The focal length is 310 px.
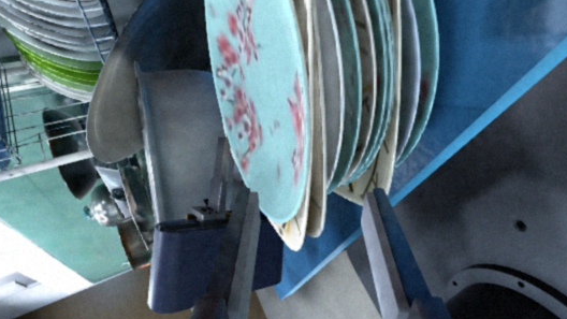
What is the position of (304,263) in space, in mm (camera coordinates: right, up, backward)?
(37, -181, -548)

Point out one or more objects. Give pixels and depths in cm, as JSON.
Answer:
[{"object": "turquoise floral plate", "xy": [266, 45], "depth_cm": 22.2}]

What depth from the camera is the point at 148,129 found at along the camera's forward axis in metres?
0.413

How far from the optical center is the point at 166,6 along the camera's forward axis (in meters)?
0.589

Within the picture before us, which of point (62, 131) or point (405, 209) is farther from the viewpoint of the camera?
point (62, 131)

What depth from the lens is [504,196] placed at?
31.2 cm

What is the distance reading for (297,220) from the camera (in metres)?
0.219

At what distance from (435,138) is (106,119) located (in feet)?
1.965

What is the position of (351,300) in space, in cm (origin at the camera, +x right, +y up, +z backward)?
(35.3, -72.2, -161.4)

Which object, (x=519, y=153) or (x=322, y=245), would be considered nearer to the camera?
(x=519, y=153)

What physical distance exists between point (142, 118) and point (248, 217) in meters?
0.714

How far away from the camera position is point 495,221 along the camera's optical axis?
1.082ft

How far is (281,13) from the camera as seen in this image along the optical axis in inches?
7.22

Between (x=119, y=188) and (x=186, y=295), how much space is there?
83.2 centimetres

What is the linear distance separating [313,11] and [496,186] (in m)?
0.287

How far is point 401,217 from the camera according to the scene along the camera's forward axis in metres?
0.467

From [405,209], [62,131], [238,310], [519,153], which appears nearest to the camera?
[238,310]

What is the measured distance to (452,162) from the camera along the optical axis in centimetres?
35.5
